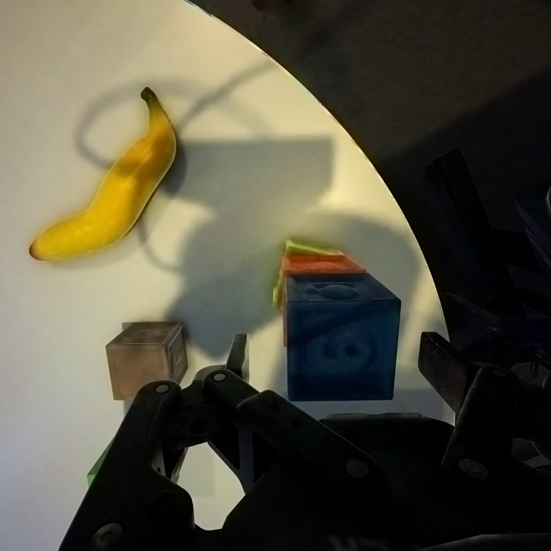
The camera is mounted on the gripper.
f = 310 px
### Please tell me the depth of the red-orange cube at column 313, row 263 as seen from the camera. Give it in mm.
226

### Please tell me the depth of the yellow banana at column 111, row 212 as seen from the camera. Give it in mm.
258

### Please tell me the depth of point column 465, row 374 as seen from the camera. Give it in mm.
119

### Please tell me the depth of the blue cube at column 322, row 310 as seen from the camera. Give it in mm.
149

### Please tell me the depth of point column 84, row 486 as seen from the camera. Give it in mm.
370

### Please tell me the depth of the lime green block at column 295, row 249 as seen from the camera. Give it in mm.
249

